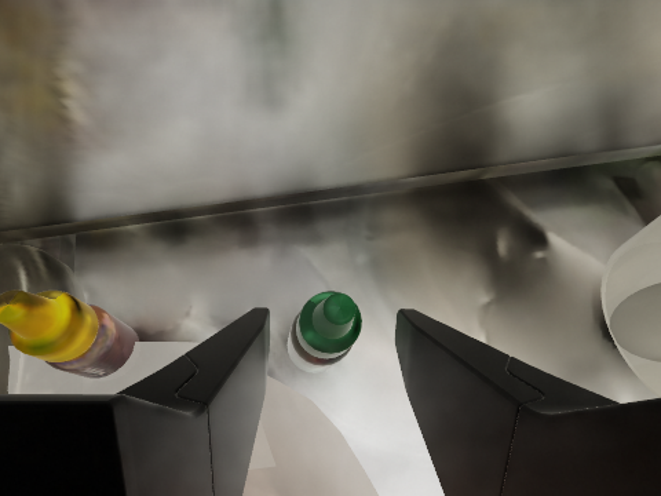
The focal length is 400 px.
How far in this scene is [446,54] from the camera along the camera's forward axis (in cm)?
9.8

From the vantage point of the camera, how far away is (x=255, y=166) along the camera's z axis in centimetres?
14.1

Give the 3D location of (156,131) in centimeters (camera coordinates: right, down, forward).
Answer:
(-4.7, -3.1, 10.6)

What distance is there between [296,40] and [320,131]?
0.141 feet

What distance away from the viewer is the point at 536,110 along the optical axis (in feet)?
0.464

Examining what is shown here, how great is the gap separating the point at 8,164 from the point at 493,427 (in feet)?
0.438

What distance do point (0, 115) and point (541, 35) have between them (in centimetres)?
12.6

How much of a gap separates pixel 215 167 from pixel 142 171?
0.077 feet

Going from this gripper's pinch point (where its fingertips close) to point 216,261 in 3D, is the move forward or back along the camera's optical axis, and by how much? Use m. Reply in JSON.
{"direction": "forward", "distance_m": 0.076}

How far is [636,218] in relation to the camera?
0.700 feet

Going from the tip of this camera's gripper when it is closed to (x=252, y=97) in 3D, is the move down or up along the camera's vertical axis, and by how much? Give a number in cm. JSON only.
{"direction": "up", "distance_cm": 5.9}

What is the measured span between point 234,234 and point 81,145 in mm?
90

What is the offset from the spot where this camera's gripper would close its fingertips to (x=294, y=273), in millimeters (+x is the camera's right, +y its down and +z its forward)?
(-18, -10, 77)

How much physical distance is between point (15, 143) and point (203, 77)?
5.4cm

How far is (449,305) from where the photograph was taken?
0.611 ft

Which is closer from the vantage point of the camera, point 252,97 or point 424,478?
point 252,97

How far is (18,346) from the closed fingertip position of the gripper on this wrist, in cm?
9.2

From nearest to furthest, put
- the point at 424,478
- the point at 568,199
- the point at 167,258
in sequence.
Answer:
the point at 424,478 → the point at 167,258 → the point at 568,199

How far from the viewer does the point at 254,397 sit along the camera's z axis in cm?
8.3

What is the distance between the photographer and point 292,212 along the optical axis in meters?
0.197

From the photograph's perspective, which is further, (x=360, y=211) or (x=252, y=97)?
(x=360, y=211)

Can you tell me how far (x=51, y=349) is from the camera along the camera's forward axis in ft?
0.373

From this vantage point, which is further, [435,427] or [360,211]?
[360,211]

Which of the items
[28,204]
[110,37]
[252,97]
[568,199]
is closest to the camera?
[110,37]

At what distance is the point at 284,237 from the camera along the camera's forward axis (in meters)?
0.192

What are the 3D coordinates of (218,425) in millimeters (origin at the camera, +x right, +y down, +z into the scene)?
(-17, 27, 60)

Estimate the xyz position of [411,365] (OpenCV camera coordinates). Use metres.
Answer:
(0.019, 0.027, 0.095)
